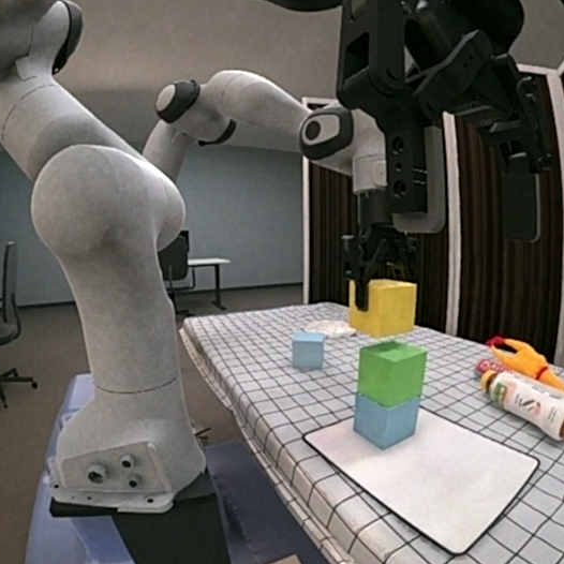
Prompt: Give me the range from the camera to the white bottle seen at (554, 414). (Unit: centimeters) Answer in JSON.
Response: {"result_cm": 34.3}

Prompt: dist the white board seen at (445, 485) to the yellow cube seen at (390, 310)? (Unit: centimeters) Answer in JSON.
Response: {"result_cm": 24.7}

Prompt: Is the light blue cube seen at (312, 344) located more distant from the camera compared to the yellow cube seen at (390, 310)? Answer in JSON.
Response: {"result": true}

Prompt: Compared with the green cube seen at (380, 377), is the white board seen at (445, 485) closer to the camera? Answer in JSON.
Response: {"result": true}

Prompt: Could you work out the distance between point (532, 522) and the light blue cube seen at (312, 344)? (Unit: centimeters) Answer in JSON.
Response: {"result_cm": 56.7}

